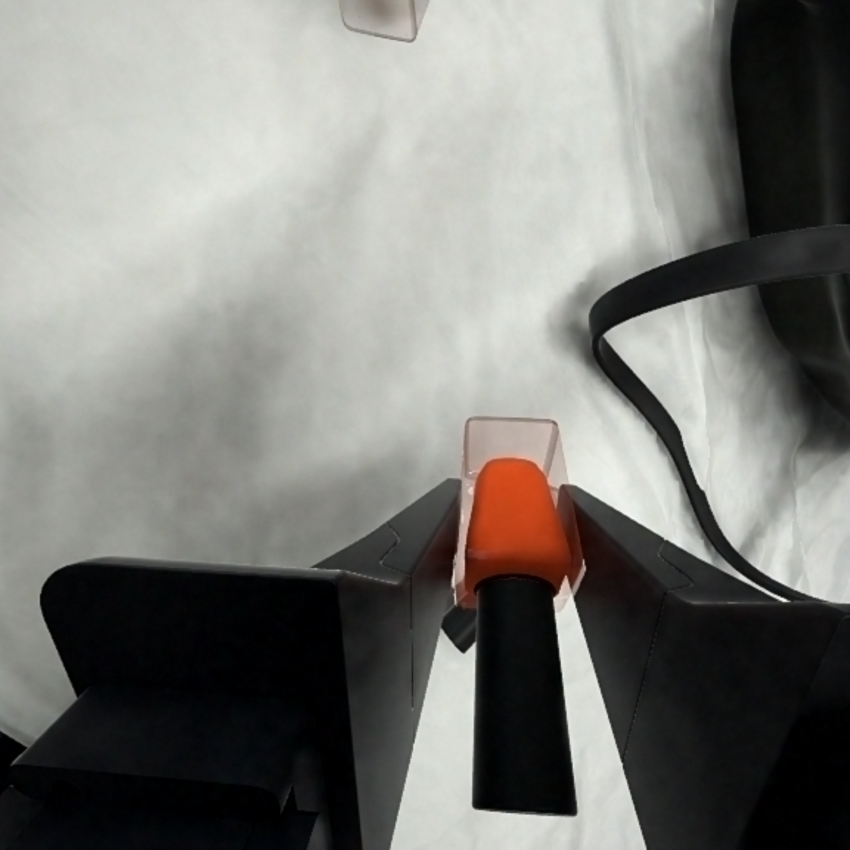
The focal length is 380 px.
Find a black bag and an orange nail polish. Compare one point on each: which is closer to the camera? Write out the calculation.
Black bag: at (822, 137), depth ≈ 16.6 cm
Orange nail polish: at (517, 509), depth ≈ 8.6 cm
Depths: 8.6 < 16.6
Closer: orange nail polish
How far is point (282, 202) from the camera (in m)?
0.129
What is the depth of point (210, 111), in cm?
12.3
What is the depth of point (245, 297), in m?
0.128
